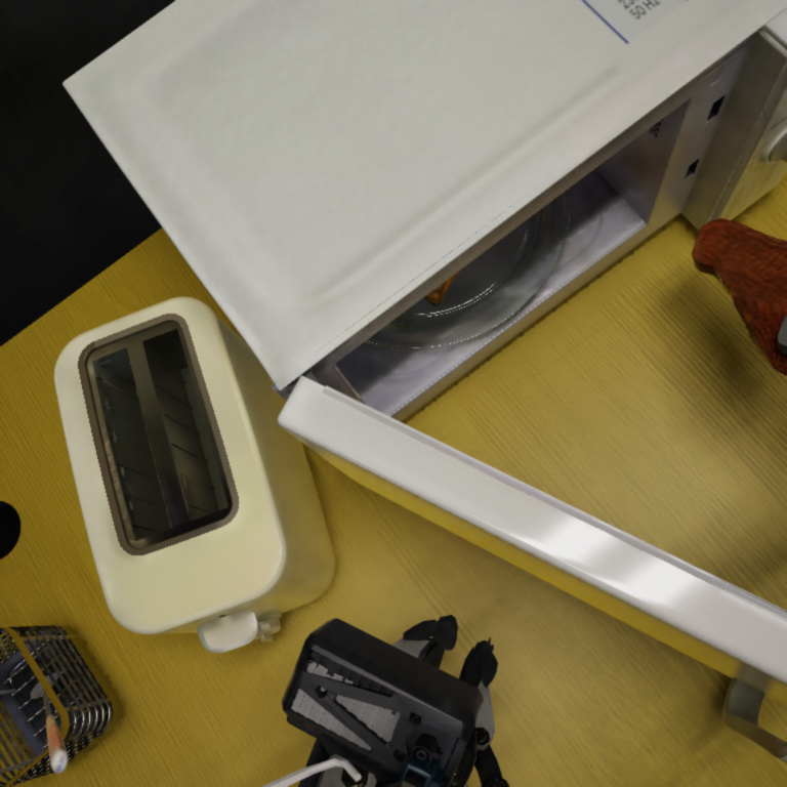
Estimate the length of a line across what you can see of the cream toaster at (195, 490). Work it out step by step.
True size: about 24.6 cm
Edge pixels: (146, 307), (238, 647)
Size in pixels = sqrt((238 - 146)^2 + (647 - 307)^2) = 352 px
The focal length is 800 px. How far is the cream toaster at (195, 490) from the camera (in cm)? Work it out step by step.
Depth = focal length * true size / size in pixels = 800 * 24.6 / 352 = 55.9 cm
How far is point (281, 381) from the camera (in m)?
0.45
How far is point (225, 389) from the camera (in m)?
0.55
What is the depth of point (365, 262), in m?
0.46
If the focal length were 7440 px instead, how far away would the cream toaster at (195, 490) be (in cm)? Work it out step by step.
Depth = focal length * true size / size in pixels = 7440 * 24.6 / 352 = 520.0 cm
